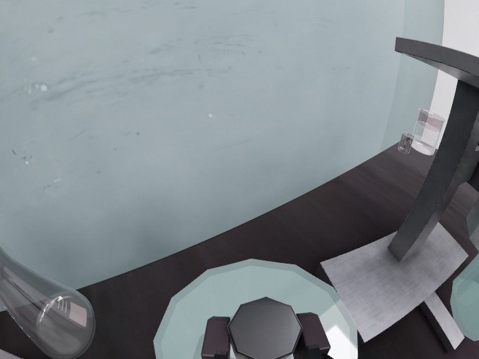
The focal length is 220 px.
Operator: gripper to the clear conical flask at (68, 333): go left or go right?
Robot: left
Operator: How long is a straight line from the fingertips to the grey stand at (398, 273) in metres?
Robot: 0.195 metres
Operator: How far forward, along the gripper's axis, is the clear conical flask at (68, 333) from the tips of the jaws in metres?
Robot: 0.018 metres
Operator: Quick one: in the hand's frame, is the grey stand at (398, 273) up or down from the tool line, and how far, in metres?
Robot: down by 0.065 metres
